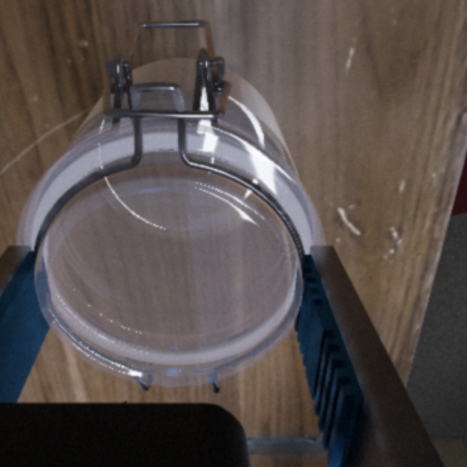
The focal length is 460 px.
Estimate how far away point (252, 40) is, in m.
0.197
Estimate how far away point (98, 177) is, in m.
0.103
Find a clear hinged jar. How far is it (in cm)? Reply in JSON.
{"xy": [127, 240], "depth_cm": 10.7}
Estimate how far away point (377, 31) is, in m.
0.195
